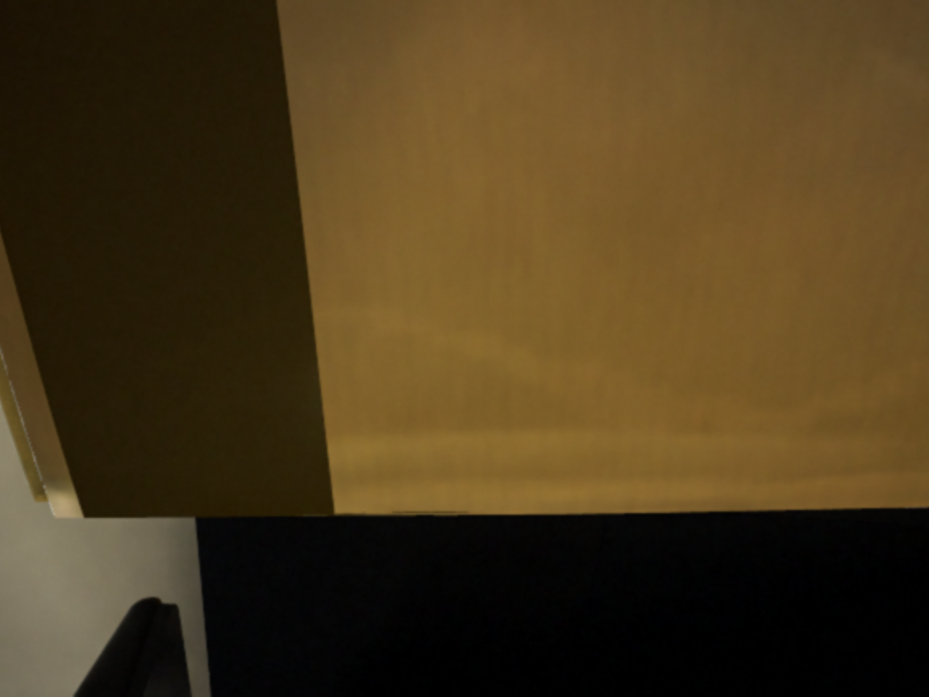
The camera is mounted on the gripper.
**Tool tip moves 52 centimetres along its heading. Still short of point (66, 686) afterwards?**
No

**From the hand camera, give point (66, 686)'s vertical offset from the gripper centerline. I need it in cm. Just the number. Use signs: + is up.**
-19.8

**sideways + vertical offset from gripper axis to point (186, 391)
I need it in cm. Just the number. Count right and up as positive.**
-7.1, -5.4

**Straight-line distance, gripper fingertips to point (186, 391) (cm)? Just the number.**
15.8

